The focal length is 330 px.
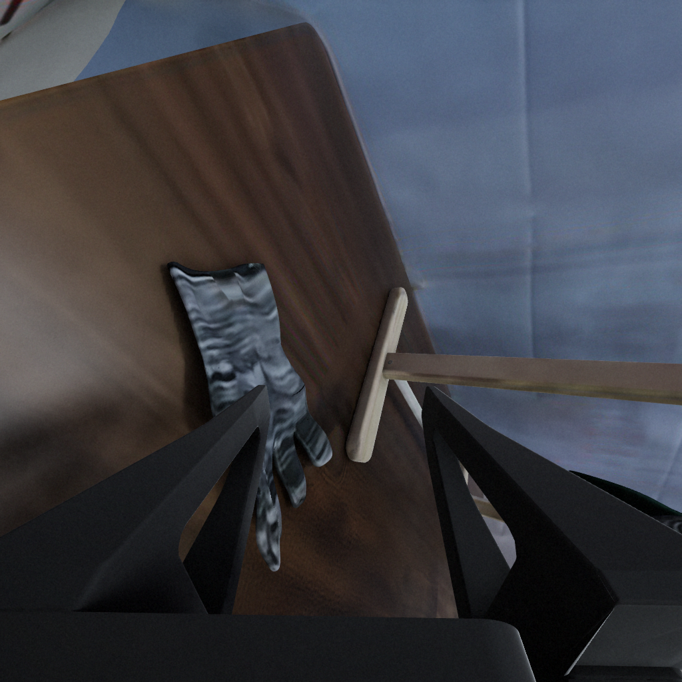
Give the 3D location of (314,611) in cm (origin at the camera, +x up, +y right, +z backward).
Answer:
(-21.1, -2.1, -25.8)

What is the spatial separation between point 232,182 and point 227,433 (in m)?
0.191

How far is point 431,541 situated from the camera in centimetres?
50.2

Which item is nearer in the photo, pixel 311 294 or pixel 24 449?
pixel 24 449

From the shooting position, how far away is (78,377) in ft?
0.454

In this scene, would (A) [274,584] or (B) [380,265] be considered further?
(B) [380,265]

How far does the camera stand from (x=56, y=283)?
0.134 m

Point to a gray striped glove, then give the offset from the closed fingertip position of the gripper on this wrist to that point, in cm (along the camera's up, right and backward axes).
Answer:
(230, 357), offset (1.2, -6.4, -6.8)

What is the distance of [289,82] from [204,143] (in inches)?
5.06

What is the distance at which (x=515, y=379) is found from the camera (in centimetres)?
28.2

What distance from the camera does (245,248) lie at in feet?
0.728

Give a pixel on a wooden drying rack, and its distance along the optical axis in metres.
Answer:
(517,371), 0.286 metres

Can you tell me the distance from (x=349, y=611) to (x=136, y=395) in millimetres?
281

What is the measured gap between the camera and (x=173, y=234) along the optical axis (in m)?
0.179

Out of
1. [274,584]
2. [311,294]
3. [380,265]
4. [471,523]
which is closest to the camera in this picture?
[471,523]

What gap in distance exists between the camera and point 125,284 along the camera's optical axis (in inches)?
6.15

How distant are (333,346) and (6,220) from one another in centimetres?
22.3

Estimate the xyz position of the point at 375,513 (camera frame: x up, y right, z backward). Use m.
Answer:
(-0.186, 0.038, -0.356)

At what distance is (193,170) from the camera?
0.629 ft
